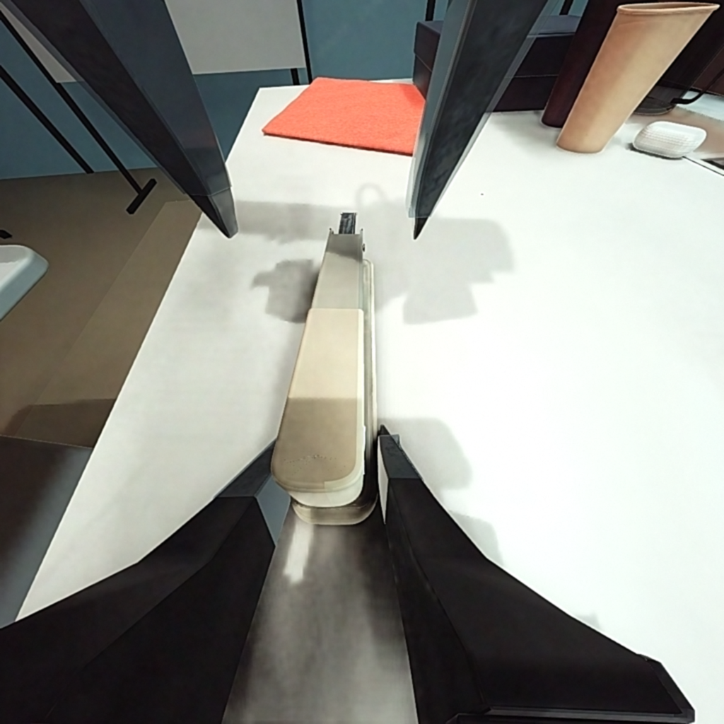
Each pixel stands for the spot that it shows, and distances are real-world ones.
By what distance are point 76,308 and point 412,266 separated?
1940 mm

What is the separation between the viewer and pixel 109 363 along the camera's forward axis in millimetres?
1017

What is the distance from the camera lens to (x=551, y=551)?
0.279 ft

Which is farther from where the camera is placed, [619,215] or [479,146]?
[479,146]

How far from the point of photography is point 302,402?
0.212 ft

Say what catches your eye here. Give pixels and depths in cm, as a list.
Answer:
- beige paper cup (645, 49): 20.2 cm
- beige stapler (333, 355): 7.5 cm
- white case (655, 141): 25.5 cm
- coral towel (330, 102): 38.7 cm

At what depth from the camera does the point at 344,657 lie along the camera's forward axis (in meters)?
0.073

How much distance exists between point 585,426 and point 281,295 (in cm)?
19.7

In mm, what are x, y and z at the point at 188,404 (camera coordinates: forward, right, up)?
(119, -96, -23)

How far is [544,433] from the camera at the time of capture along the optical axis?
10.7cm

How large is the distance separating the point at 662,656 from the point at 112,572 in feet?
0.654

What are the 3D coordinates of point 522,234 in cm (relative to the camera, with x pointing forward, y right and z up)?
(18.9, 14.0, 11.2)

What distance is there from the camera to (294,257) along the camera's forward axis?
181mm

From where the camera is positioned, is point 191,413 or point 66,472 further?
point 66,472

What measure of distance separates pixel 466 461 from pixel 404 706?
7.9 centimetres

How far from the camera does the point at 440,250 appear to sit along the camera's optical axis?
0.180 metres

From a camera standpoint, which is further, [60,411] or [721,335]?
[60,411]

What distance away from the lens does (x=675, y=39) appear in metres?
0.195
